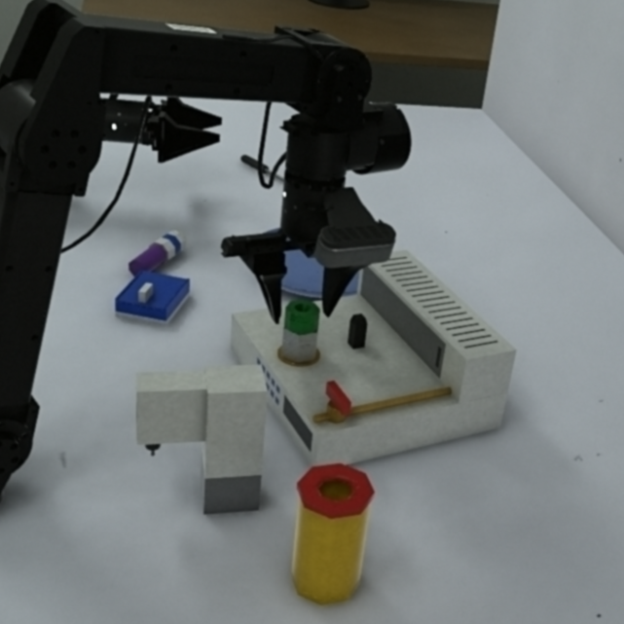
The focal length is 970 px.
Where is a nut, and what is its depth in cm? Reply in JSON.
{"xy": [298, 314], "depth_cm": 96.1}
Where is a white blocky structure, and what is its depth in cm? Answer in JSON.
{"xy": [241, 392], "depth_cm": 79.0}
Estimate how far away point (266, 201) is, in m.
1.442
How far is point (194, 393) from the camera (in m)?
0.785
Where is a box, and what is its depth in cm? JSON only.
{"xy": [154, 294], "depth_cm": 111.5}
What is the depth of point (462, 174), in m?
1.654
